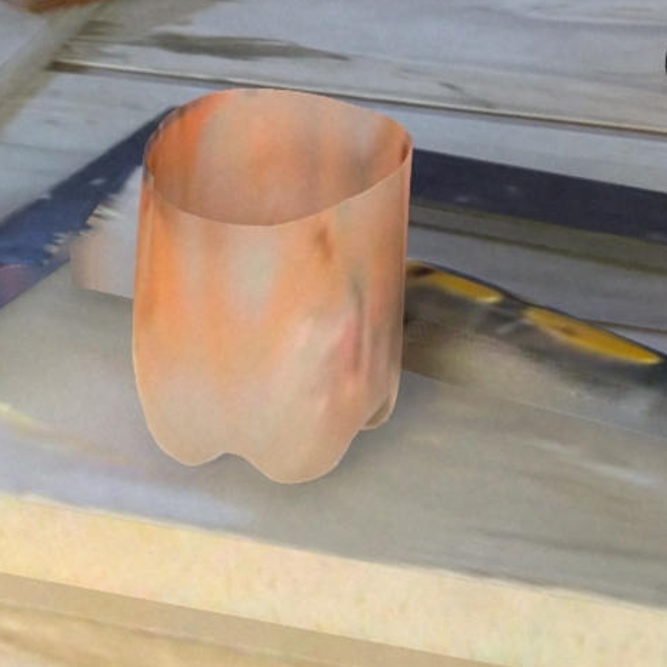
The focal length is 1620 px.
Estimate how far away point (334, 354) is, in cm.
50.9
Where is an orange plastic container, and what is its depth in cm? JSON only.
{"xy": [279, 310], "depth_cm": 49.0}
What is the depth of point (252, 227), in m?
0.47
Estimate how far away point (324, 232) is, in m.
0.48
